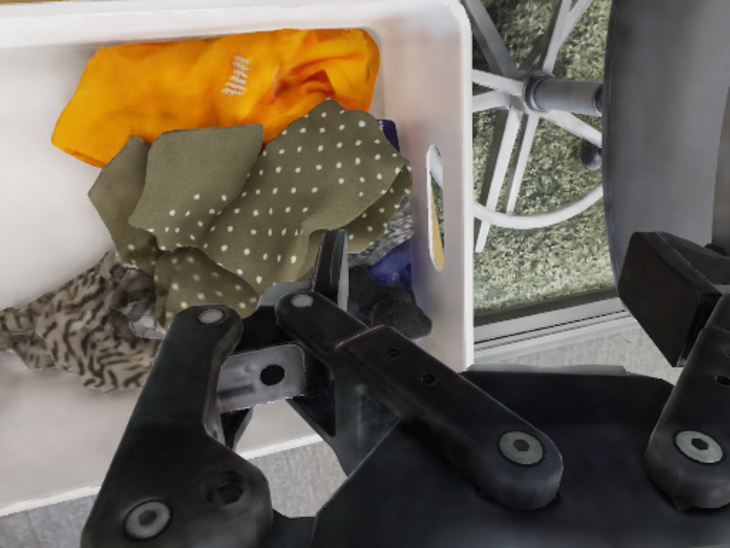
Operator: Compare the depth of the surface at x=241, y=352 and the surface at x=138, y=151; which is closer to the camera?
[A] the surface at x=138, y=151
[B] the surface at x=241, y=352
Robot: [B]
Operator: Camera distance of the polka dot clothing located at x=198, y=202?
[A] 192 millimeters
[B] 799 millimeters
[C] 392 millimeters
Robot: [C]
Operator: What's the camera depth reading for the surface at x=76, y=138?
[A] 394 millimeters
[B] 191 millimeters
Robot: [A]
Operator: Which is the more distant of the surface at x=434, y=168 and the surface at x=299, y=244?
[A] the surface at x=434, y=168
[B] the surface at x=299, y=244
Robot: [A]
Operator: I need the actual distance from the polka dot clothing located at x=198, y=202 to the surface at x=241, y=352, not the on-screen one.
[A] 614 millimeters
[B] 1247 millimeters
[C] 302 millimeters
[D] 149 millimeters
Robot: [C]
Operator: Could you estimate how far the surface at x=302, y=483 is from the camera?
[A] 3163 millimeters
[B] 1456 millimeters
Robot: [B]
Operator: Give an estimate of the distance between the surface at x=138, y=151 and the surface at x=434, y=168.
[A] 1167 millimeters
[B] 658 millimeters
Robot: [B]
